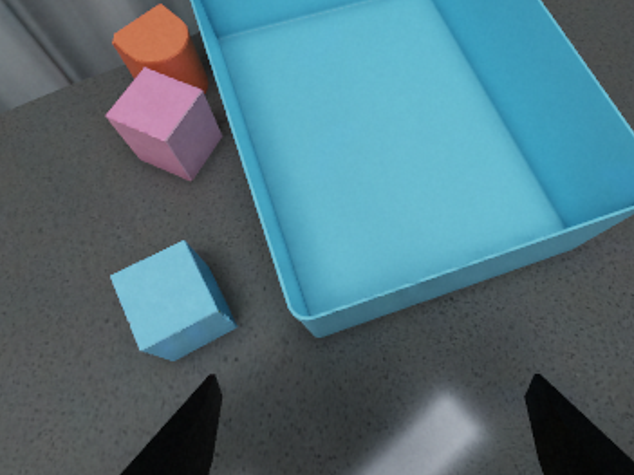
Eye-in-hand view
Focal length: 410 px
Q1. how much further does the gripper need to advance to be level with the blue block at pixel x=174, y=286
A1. 14.1 centimeters.

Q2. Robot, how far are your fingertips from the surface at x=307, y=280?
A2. 22.3 centimeters.

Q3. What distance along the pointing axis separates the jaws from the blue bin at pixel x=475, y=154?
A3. 28.9 centimeters.

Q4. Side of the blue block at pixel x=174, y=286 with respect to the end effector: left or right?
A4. Left.

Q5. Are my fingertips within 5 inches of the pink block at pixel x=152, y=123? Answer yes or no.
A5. No.

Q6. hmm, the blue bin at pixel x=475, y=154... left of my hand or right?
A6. Right.

